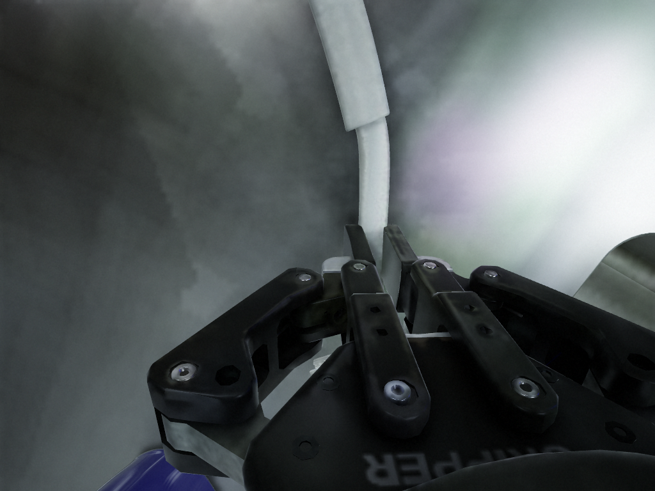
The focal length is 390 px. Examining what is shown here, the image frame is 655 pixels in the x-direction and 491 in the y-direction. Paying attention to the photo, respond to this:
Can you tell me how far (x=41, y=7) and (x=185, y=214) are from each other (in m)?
0.11

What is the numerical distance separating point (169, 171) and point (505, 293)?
0.16 metres

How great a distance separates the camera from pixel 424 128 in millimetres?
181

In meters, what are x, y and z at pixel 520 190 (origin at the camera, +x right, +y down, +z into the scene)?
(0.092, -0.026, 0.186)

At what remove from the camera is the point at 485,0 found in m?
0.17

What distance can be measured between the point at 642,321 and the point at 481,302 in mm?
378

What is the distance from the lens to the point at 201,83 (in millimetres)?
182

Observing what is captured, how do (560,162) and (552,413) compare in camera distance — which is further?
(560,162)

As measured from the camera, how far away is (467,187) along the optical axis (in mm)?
187

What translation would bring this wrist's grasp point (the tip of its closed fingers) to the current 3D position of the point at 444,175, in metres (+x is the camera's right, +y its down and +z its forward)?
(0.037, -0.033, 0.012)

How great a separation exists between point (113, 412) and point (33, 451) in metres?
0.07

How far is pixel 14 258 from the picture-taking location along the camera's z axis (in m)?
0.21

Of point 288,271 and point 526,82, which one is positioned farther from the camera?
point 526,82

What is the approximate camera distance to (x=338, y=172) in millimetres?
189

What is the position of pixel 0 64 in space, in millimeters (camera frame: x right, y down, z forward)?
(-156, -86, 186)

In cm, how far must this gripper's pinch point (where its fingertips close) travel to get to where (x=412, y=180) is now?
4.1

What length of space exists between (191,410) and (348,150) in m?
0.14

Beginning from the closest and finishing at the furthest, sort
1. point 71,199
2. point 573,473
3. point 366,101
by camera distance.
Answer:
point 573,473
point 366,101
point 71,199

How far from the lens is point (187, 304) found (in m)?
0.21

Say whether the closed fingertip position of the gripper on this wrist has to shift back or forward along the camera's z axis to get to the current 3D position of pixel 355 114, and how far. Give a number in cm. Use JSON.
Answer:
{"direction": "back", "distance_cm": 2.2}

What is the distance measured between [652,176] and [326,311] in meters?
0.17

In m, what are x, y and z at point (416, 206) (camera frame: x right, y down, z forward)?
(0.044, -0.019, 0.191)

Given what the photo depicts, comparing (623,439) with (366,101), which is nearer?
(623,439)

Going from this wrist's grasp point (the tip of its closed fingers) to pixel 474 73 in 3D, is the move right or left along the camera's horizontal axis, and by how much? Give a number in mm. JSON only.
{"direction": "right", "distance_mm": 47}

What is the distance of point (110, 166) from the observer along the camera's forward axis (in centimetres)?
19.5

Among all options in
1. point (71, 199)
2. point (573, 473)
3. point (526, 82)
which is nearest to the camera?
point (573, 473)

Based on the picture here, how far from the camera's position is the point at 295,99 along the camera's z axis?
18.2cm
